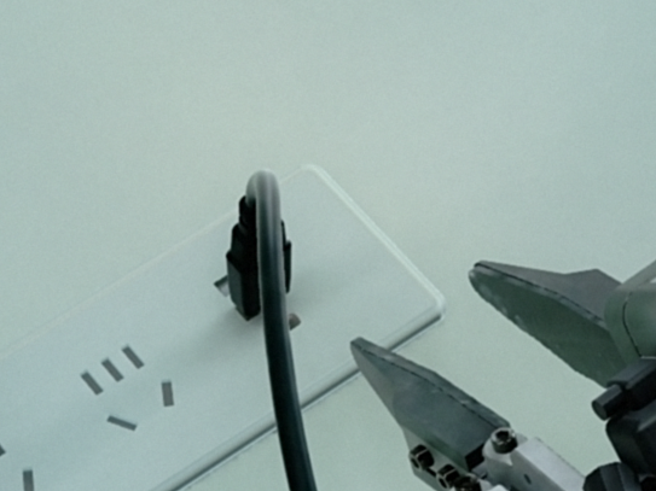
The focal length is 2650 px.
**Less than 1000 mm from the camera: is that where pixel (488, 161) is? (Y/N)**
Y.

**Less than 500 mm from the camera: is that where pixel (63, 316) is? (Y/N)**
N.

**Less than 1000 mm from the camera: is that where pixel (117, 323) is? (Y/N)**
Y.

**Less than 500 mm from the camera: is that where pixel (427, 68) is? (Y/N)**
N.

